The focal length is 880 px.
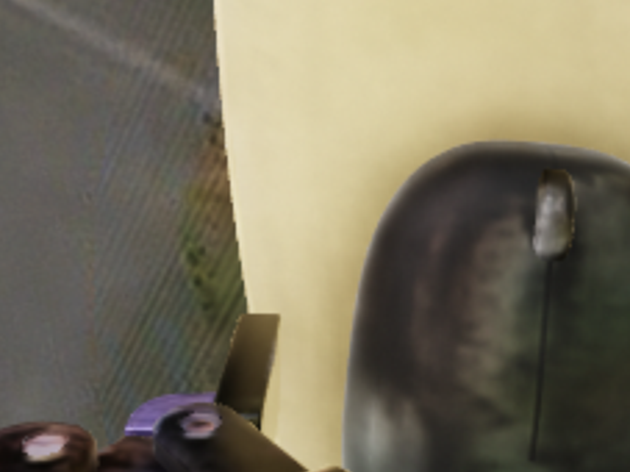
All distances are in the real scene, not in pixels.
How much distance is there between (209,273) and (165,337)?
93mm

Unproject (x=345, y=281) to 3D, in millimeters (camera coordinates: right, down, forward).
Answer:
(6, 9, 172)

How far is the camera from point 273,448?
107mm

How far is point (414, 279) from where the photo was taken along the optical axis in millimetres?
146

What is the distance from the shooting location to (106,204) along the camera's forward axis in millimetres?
938

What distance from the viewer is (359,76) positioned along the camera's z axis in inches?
6.30

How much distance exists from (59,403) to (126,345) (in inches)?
4.39

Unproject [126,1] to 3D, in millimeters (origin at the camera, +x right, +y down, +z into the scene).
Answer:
(-182, -225, 875)

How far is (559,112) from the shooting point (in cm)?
16.0

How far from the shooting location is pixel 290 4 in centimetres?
15.7

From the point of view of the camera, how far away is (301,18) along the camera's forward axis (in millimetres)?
158

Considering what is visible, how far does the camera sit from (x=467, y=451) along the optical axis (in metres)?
0.14

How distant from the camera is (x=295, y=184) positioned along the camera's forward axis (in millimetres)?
167

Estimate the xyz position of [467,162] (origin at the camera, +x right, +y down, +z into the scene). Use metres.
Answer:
(0.026, -0.012, 0.149)

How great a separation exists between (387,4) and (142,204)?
0.80 m
